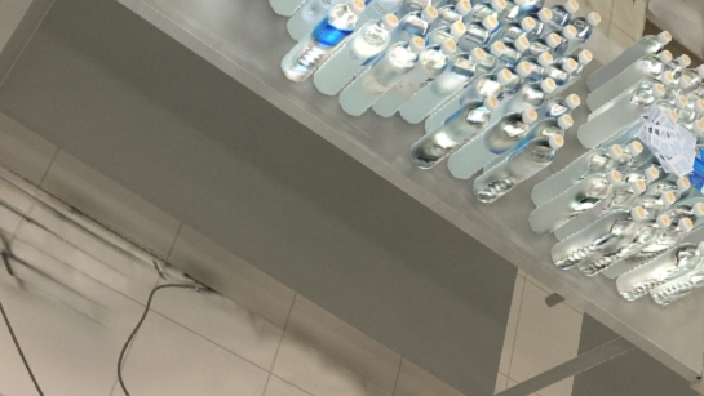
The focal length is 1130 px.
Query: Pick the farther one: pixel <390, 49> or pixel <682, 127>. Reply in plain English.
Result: Of pixel <390, 49> and pixel <682, 127>, the more remote from the camera is pixel <682, 127>.
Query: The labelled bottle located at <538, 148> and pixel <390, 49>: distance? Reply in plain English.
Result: Pixel <390, 49> lies at a distance from the labelled bottle located at <538, 148> of about 0.36 m.
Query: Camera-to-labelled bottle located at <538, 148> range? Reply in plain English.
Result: The range from the camera to the labelled bottle located at <538, 148> is 2.27 m.
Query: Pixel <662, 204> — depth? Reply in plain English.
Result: From the viewpoint of this photo, pixel <662, 204> is 2.39 m away.
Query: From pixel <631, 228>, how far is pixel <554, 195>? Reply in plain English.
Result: From pixel <631, 228> to pixel <554, 195> it is 0.21 m.
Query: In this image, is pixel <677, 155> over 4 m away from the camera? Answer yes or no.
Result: No
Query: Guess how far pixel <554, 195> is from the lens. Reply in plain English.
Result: Seen from the camera, pixel <554, 195> lies at a depth of 2.46 m.
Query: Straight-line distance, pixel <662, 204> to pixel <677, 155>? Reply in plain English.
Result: From pixel <662, 204> to pixel <677, 155> it is 0.12 m.
